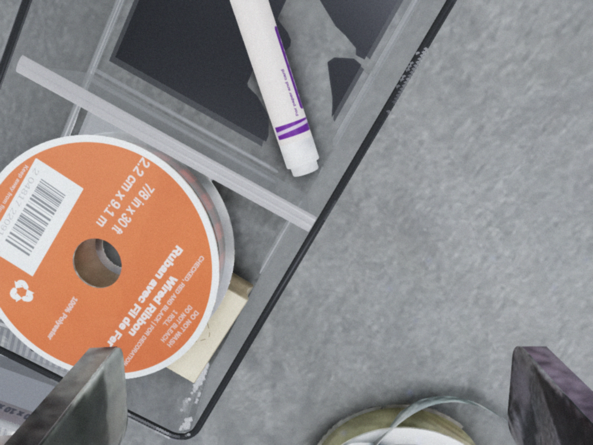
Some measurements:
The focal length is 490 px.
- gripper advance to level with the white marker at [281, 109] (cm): 10.1
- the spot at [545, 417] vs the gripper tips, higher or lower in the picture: lower
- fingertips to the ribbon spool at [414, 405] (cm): 15.7
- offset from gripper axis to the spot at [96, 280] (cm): left 8.9, then down 1.0
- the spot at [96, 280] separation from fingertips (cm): 12.4
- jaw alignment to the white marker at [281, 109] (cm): left 1.1, then up 6.0
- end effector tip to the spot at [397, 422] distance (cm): 14.7
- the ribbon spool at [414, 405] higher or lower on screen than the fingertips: lower
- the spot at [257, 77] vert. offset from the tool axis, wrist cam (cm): up 7.3
